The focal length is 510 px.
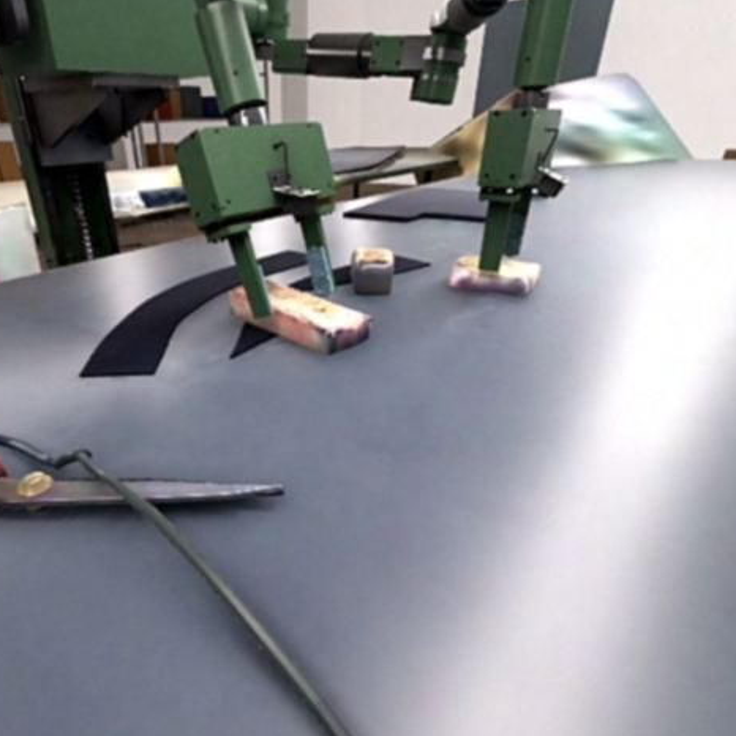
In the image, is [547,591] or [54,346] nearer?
[547,591]

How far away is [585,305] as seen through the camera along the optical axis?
634 millimetres

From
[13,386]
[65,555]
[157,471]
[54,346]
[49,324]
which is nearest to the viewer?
[65,555]

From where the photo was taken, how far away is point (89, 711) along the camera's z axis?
16.5cm

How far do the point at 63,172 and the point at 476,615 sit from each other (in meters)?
1.06

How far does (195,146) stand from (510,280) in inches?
15.43

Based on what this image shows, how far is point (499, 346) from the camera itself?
51.2 cm

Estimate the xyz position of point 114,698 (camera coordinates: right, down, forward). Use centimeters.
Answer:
(-9.6, 12.7, 17.0)

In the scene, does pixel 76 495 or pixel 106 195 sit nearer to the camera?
pixel 76 495

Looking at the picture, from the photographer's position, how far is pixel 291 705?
0.18 metres

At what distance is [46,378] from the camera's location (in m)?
0.40

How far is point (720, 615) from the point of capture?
0.24 metres

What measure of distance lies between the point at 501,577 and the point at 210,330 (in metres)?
0.38

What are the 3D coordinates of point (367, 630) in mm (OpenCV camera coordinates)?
(-1, 113, 212)

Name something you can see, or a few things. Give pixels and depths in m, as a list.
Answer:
- power cord (199, 563): 0.211 m
- curved dark fabric strip (133, 352): 0.451 m
- pinkish rectangular block (289, 319): 0.492 m
- cream block (526, 274): 0.656 m

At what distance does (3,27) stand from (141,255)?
32.5cm

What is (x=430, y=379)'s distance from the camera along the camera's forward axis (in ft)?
1.44

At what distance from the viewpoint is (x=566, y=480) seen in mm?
323
